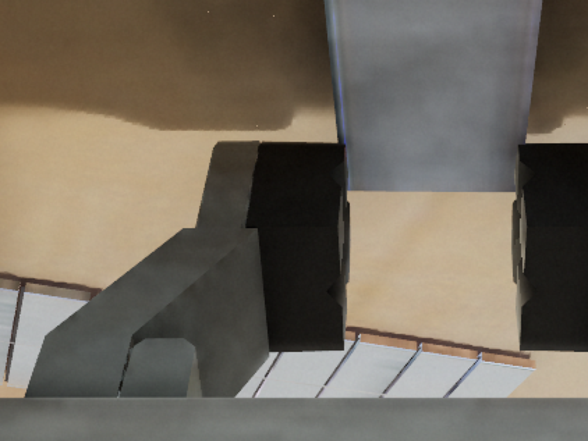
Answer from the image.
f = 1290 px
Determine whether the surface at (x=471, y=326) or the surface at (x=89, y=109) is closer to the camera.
The surface at (x=89, y=109).
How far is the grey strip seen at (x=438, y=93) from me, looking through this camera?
About 5.3 in.
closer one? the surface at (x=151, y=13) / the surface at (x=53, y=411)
The surface at (x=53, y=411).
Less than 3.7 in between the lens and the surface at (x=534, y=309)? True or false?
False.
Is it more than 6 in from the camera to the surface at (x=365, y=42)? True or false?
False.
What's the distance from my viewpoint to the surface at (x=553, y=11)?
About 5.5 in.
